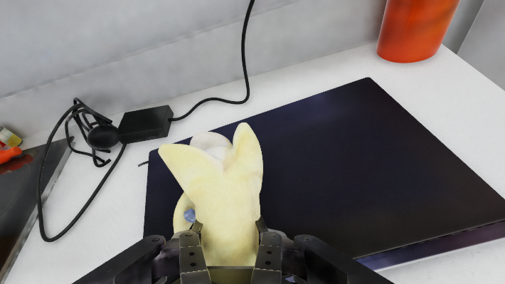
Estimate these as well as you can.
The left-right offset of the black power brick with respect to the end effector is 15.3 cm left.
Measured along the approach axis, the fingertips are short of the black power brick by 23.2 cm.
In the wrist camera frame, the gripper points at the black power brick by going up.
